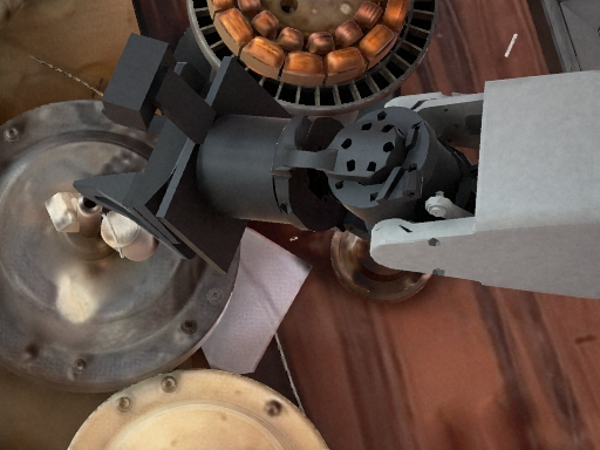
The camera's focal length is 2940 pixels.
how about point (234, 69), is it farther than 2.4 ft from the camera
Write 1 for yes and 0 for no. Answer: 1
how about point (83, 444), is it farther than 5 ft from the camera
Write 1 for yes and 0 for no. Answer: 1
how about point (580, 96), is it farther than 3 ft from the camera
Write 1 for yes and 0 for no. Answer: 1
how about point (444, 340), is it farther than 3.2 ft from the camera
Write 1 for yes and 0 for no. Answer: 1
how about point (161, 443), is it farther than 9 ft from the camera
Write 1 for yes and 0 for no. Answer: 0
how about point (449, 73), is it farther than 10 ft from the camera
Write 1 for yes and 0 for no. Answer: 0
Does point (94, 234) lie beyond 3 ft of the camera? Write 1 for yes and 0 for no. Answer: 1
